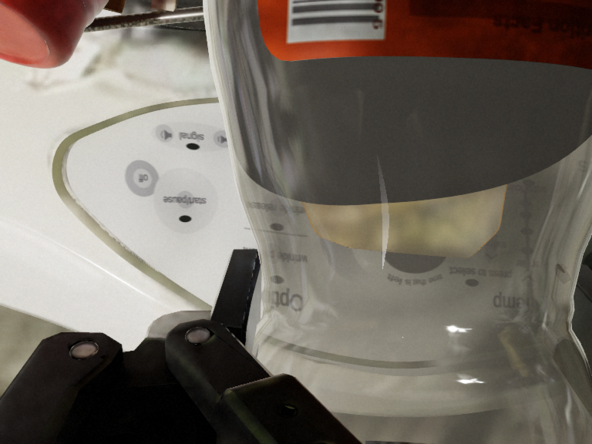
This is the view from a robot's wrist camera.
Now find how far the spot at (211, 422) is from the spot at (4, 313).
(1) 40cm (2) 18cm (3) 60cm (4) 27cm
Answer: (3) 60cm
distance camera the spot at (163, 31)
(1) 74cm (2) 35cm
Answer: (2) 35cm
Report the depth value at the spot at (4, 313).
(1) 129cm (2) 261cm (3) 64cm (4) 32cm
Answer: (3) 64cm
